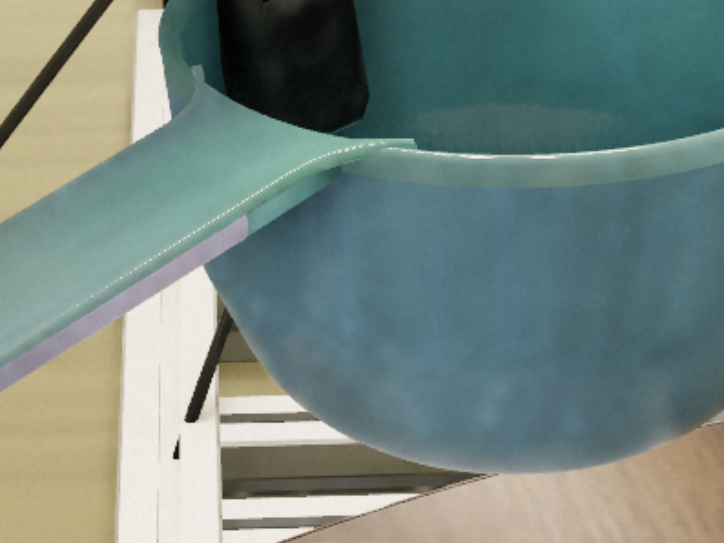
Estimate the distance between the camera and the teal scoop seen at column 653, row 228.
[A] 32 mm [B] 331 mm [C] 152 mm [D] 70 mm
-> [B] 331 mm
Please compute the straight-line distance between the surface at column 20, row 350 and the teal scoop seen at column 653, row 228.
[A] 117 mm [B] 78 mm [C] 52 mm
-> [B] 78 mm
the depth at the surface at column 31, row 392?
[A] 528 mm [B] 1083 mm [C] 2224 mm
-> [B] 1083 mm
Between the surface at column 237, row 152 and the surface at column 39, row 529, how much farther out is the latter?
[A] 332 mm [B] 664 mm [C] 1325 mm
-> [B] 664 mm
